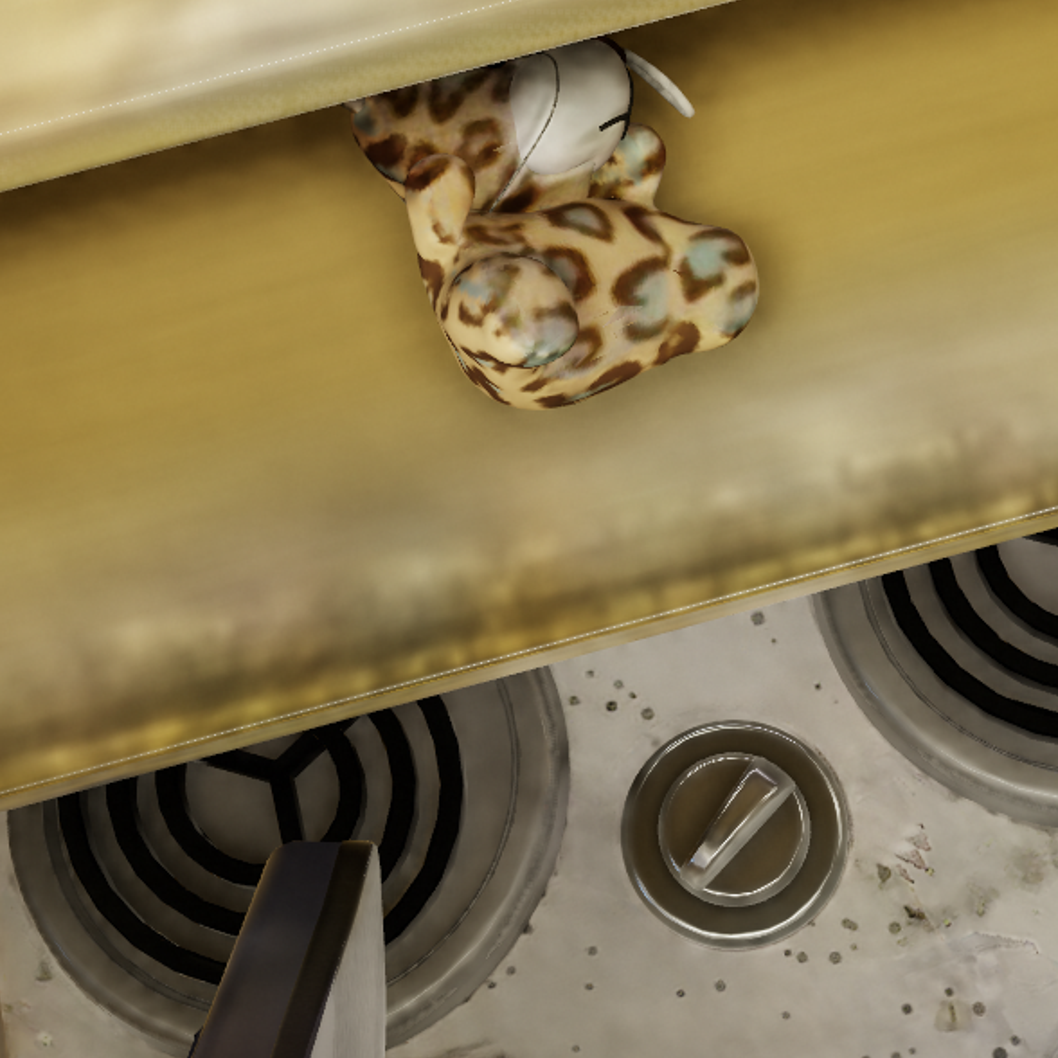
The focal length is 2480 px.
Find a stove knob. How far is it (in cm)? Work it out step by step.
Position in the image: (708, 837)
Edge pixels: (734, 752), (734, 906)
Apparent span = 906 - 752 = 154 px
Actual span ≈ 3.6 cm
Distance from the camera = focal length · actual span / apparent span = 2480 · 3.6 / 154 = 58.0 cm
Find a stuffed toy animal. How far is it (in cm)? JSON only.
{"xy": [565, 285], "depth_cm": 34.2}
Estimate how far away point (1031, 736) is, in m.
0.579
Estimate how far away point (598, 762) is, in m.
0.596
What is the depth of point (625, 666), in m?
0.603
